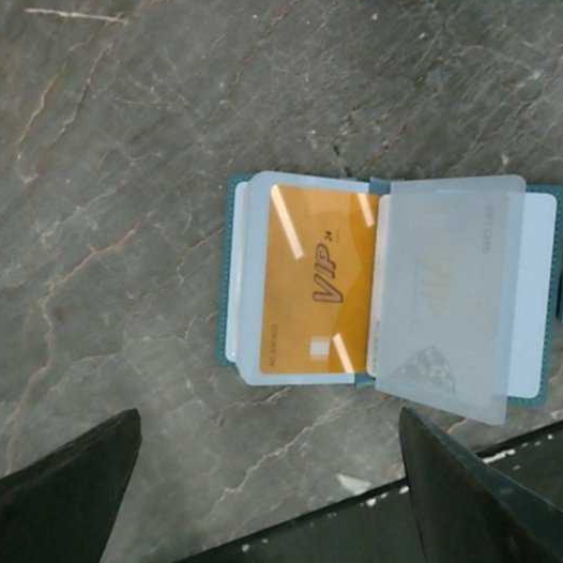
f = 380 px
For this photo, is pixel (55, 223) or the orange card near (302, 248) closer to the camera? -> the orange card near (302, 248)
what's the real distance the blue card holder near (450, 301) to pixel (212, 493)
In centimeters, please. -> around 16.9 cm
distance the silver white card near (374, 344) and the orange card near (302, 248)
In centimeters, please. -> around 5.7 cm
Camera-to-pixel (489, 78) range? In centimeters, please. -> around 17.4 cm
